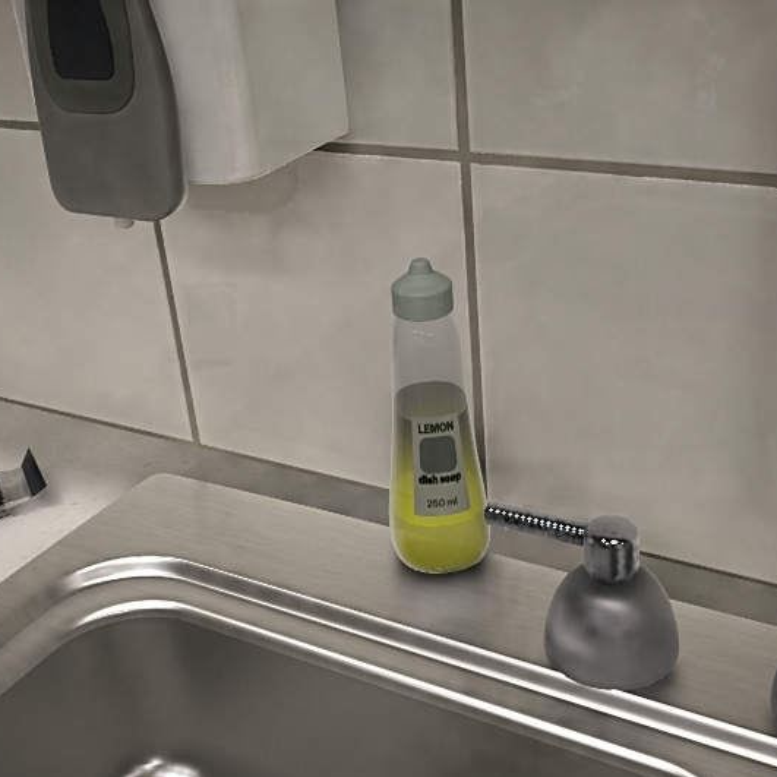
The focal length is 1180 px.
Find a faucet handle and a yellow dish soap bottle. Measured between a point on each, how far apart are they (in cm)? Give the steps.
Faucet handle: at (618, 564), depth ≈ 50.3 cm
Yellow dish soap bottle: at (426, 523), depth ≈ 58.3 cm
Gap across the image ≈ 7.8 cm
Depth gap = 58.3 − 50.3 = 8.0 cm
Total distance = √(gap across the image² + depth gap²) = √(7.8² + 8.0²) = 11.2 cm
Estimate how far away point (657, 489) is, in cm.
58.2
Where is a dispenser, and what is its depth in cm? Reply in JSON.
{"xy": [130, 89], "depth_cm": 50.4}
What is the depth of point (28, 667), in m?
0.591
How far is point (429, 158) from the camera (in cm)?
56.7
